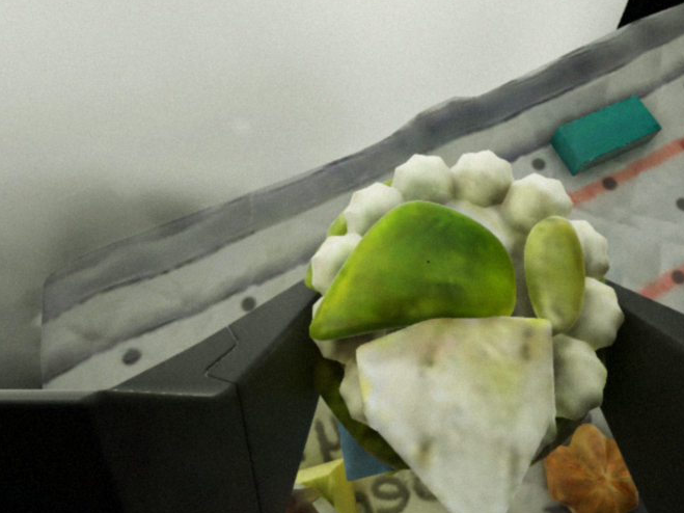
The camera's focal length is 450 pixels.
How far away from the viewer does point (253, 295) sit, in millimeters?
Looks like 262 millimeters.

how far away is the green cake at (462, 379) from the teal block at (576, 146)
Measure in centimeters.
The distance is about 23.5 centimeters.

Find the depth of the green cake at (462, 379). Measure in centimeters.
6.5 centimeters or so.

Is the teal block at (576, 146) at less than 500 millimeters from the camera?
yes

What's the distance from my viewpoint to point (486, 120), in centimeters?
About 27.8 centimeters.

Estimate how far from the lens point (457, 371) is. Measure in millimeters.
Depth: 66 millimeters.

